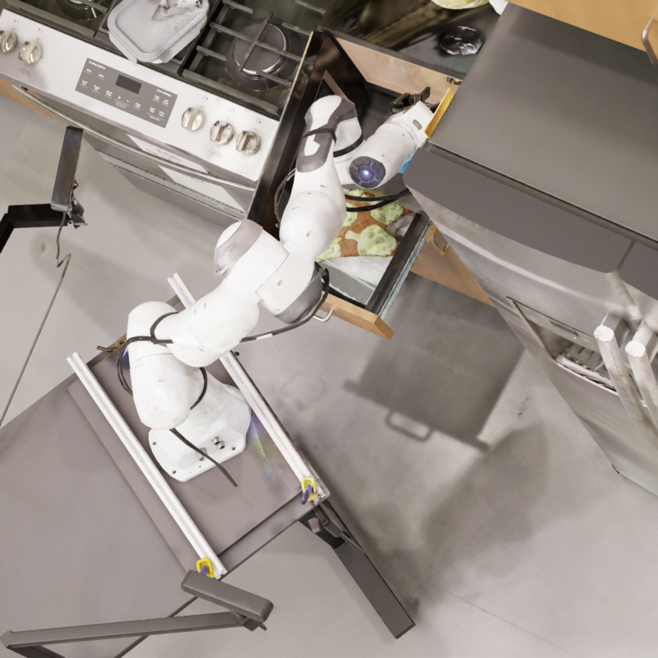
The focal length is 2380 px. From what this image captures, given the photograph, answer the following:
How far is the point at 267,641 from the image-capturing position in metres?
5.632

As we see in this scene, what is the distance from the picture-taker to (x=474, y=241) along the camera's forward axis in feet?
13.133

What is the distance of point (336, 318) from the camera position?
5.849m

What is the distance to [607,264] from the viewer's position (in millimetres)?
3766

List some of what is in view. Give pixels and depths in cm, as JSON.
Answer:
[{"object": "stove knob", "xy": [218, 133], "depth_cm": 502.3}, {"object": "lidded dish", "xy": [147, 38], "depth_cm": 507.7}, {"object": "open drawer", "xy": [380, 302], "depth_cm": 497.8}]

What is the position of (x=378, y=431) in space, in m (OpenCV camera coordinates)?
(0.119, 0.246, 5.716)

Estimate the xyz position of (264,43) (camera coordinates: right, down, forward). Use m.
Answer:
(-0.137, -0.605, 5.049)

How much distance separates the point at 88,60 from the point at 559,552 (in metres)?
1.549

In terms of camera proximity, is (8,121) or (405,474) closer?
(405,474)

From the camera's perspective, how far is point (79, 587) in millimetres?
4856

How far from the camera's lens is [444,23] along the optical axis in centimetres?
468.3

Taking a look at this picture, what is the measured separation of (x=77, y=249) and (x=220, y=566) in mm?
1626

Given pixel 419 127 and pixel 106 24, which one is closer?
pixel 419 127

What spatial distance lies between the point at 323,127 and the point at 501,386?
1.280 metres

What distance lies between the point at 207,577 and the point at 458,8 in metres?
1.224

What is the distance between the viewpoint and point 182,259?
19.820 ft

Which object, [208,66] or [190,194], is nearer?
[208,66]

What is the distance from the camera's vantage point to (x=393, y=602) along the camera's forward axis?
5.482 m
